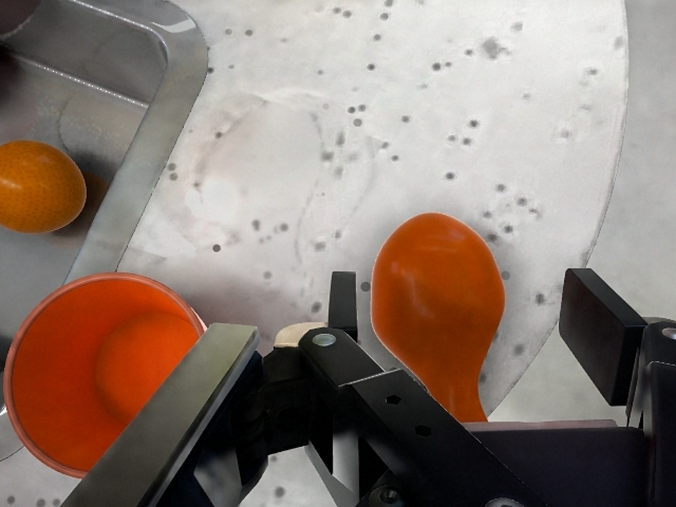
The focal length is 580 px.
[INFO] lateral correction for the orange fruit: Left
[INFO] point (57, 35) offset left or right of the gripper: 16.1 cm to the left
[INFO] left/right shift for point (468, 289): 0.6 cm to the right
[INFO] point (147, 305) sideways correction: 10.1 cm to the left
[INFO] point (57, 35) forward distance from tips along the tool axis: 13.1 cm
